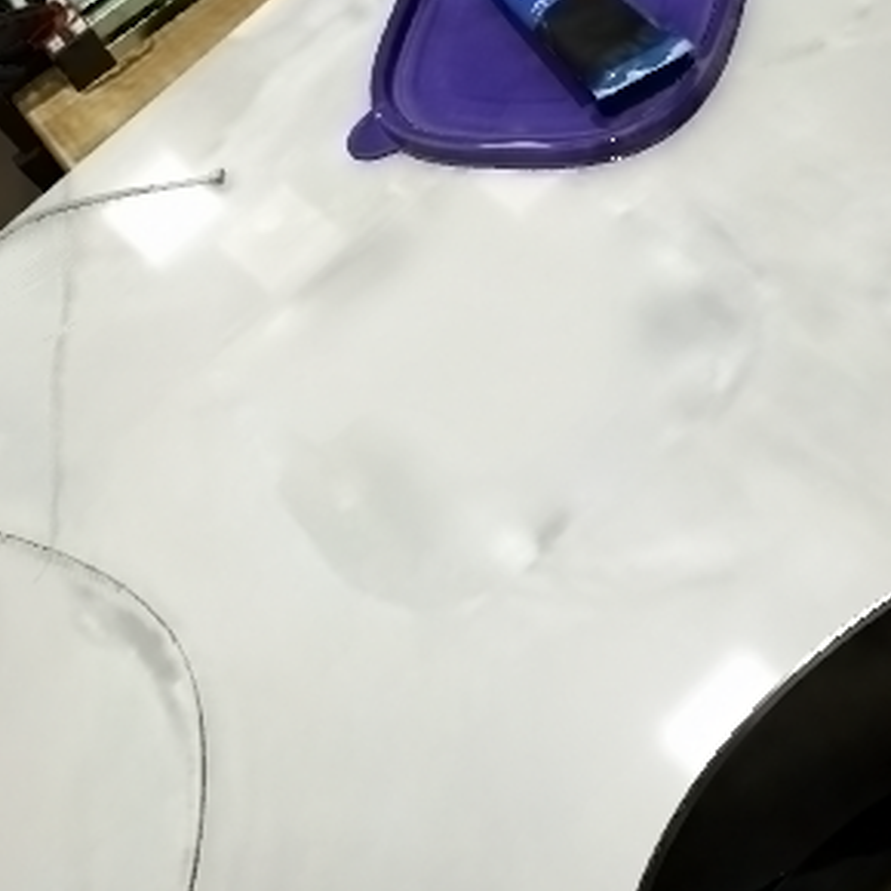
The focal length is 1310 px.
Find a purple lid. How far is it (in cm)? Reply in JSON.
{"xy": [440, 41], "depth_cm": 63.0}
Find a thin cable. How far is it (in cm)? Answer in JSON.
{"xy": [219, 179], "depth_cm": 63.1}
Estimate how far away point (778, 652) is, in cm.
44.8
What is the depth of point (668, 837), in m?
0.283
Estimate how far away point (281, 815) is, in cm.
47.6
